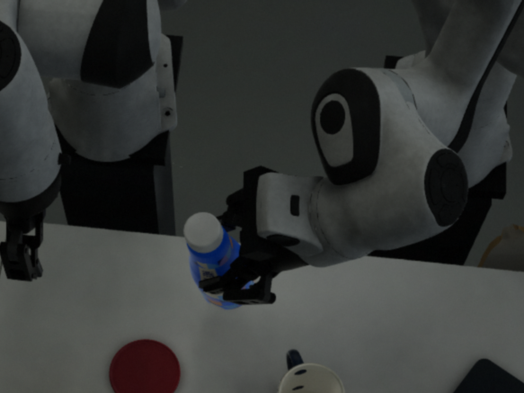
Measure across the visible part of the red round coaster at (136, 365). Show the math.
Physical size ~ 9.0 cm
Edge pixels: (108, 373), (180, 373)
Size in pixels = 180 - 108 = 72 px
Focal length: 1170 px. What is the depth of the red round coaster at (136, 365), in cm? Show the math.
Distance from the camera = focal length * physical size / size in pixels = 1170 * 9.0 / 72 = 146.2 cm
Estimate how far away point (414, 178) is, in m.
1.07
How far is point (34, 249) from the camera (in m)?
1.16
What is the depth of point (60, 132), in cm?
160.7
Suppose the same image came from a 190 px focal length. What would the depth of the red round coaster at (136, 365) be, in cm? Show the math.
Distance from the camera = focal length * physical size / size in pixels = 190 * 9.0 / 72 = 23.8 cm
